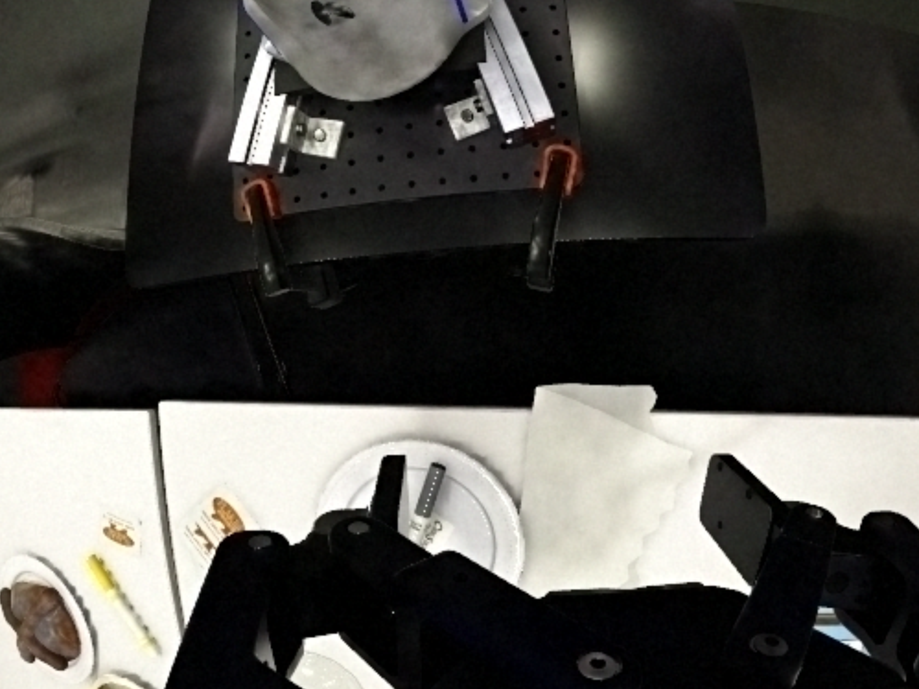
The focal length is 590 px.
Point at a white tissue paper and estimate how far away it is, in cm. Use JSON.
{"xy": [584, 454], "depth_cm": 47.5}
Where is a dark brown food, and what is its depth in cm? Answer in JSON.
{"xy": [45, 638], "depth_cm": 58.1}
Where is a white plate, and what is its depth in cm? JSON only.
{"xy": [69, 677], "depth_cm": 61.7}
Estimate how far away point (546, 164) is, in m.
0.424
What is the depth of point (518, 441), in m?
0.487
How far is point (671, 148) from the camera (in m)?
0.425
